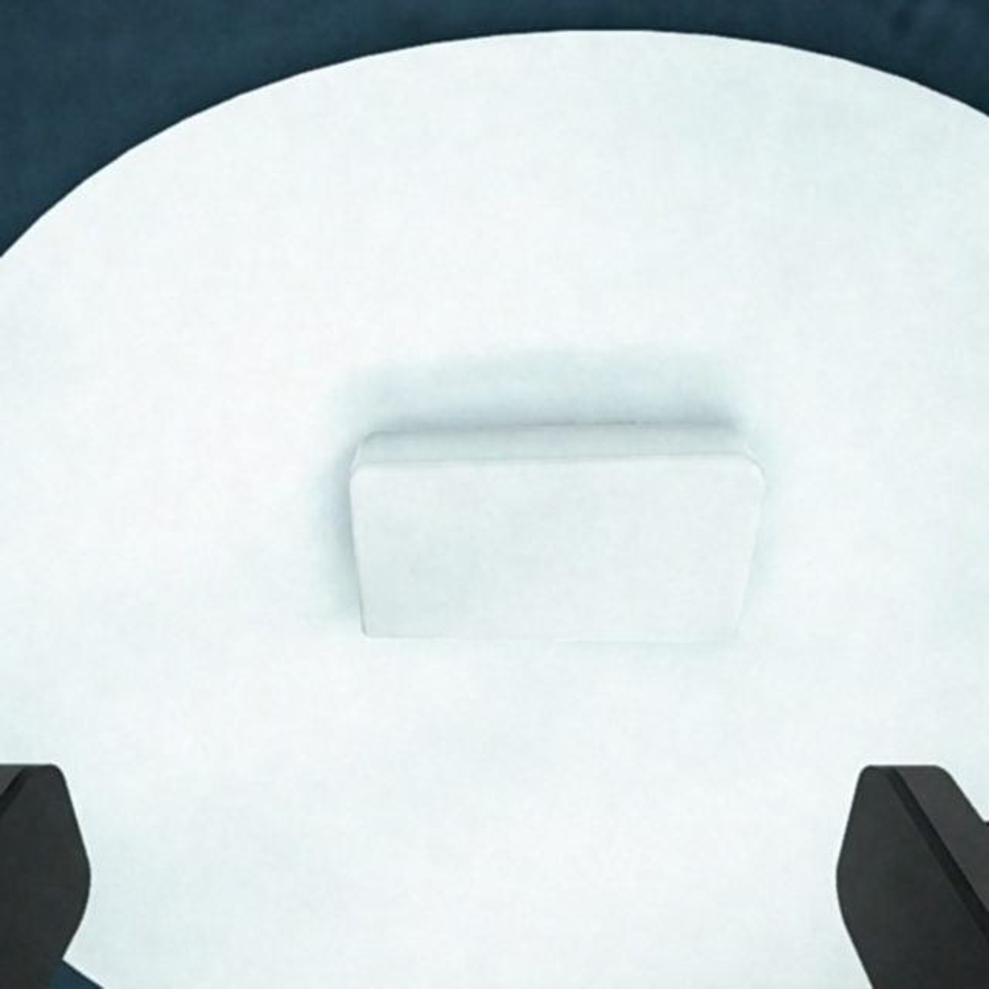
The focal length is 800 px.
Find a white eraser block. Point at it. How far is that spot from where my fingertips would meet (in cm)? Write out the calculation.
Where the fingertips would meet: pixel (463, 784), depth ≈ 9.3 cm
White eraser block: pixel (584, 547), depth ≈ 11.0 cm
Ahead = object depth − fingertip depth = 11.0 − 9.3 = 1.7 cm
Right of the fingertips ≈ 1.6 cm
Down from the fingertips ≈ -2.7 cm
Total distance = √(ahead² + right² + down²) = √(1.7² + 1.6² + (-2.7)²) = 3.6 cm
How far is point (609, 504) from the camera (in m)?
0.11
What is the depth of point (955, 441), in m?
0.11
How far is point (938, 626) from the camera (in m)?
0.13
